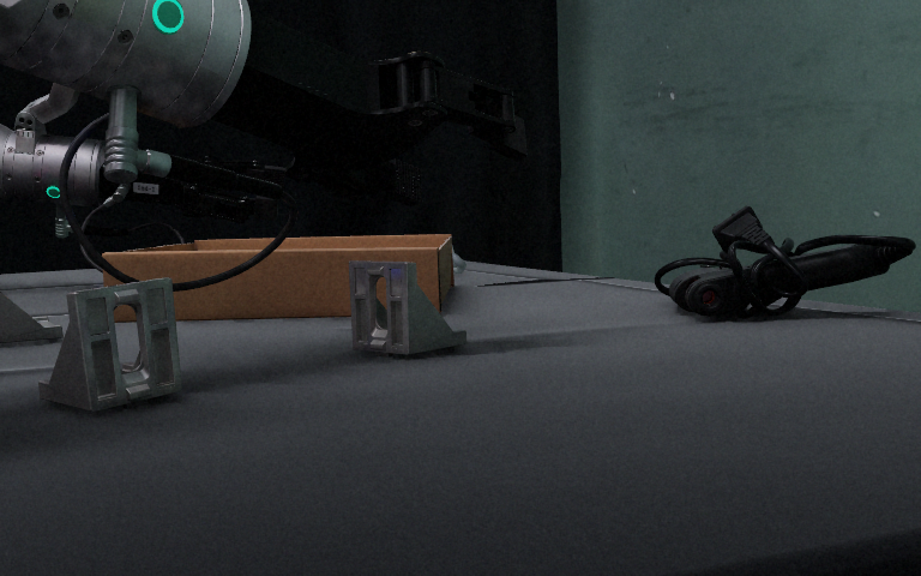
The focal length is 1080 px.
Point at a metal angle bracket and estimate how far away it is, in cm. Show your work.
Location: (103, 385)
Edge pixels: (100, 286), (112, 406)
Size in the image = √((112 − 100)² + (406 − 286)²) = 121 px
Real size ≈ 4.0 cm
Depth = focal length × real size / size in the image = 1080 × 4.0 / 121 = 35.7 cm
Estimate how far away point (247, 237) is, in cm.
156.3
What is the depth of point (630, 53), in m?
1.357
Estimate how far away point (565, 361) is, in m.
0.440
